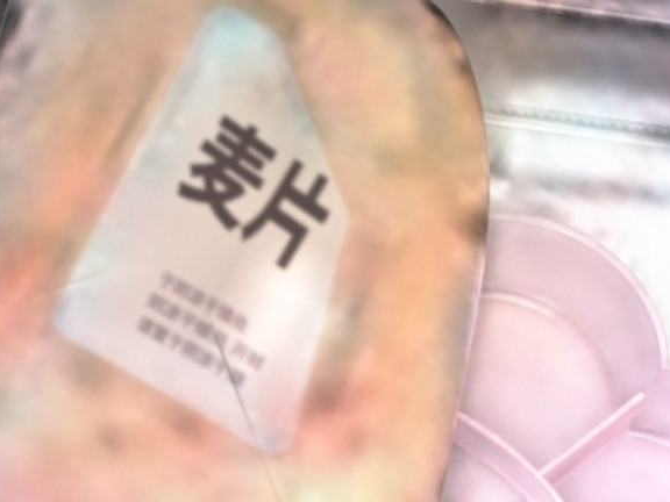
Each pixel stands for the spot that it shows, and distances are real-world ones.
the spot at (263, 436) → the spot at (129, 87) length: 6.6 cm
direct distance the spot at (403, 263)–the spot at (208, 80): 4.6 cm
camera-to-spot at (263, 436) distance: 55.2 cm
lens-to-spot at (619, 386) distance: 58.3 cm
the spot at (208, 80) depth from viewpoint: 57.4 cm
the spot at (414, 244) to the spot at (619, 386) dist: 4.5 cm
the spot at (403, 263) depth: 56.9 cm
